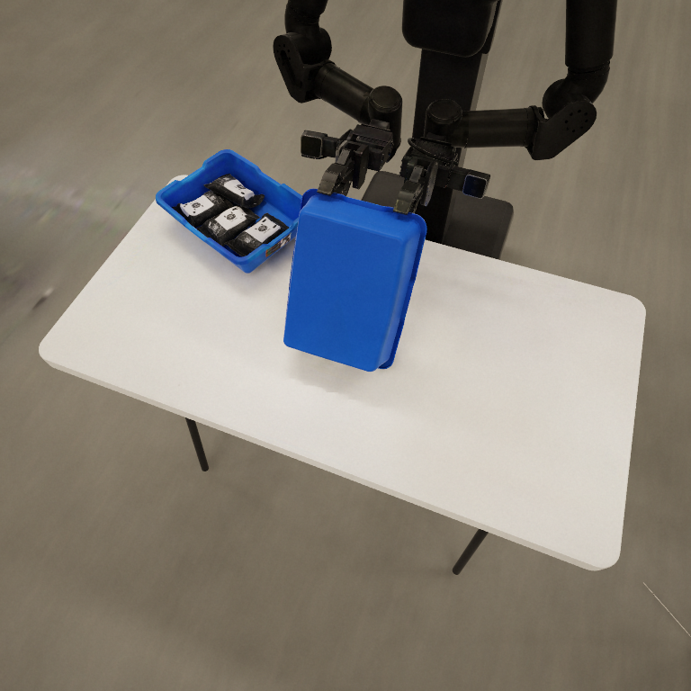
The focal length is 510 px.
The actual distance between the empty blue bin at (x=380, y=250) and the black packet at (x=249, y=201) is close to 53 centimetres.
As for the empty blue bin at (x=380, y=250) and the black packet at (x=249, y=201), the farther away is the black packet.
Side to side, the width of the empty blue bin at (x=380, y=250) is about 23 centimetres.
